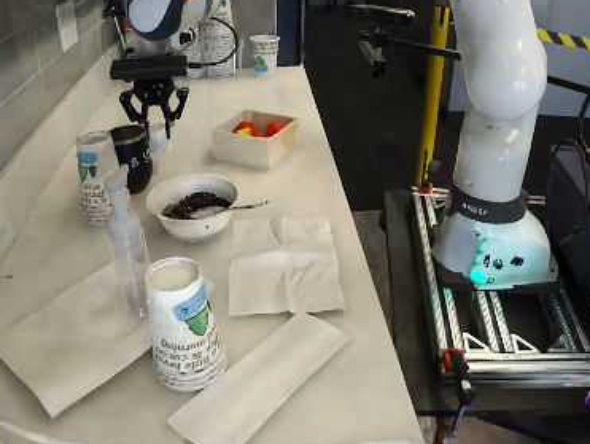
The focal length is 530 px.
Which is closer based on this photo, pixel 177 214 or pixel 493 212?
pixel 493 212

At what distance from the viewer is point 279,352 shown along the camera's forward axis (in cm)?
61.9

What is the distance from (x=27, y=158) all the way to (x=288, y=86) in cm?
78.9

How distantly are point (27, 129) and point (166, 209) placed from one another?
14.06 inches

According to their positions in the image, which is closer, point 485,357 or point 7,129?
point 485,357

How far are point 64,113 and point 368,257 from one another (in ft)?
4.763

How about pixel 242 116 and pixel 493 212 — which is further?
pixel 242 116

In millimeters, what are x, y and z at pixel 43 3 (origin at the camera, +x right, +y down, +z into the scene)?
(-544, -467, 982)

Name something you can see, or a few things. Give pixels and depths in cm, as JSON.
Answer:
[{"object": "white cable", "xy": [64, 443], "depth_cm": 38.6}, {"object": "folded white paper", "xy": [245, 401], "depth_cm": 55.2}, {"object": "creased white paper", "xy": [260, 271], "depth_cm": 75.5}, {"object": "paper sheet", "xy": [97, 344], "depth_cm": 62.4}]

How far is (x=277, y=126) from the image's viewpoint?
1.069 m

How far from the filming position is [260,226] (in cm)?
85.2

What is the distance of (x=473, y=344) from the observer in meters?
0.719

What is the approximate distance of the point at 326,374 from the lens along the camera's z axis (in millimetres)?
596

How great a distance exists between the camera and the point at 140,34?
0.770m

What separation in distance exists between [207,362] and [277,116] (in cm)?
66.8

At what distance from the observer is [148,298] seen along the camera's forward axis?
20.96 inches

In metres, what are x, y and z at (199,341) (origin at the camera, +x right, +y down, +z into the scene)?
(-0.104, 0.127, 0.553)

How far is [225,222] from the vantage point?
82.8 centimetres
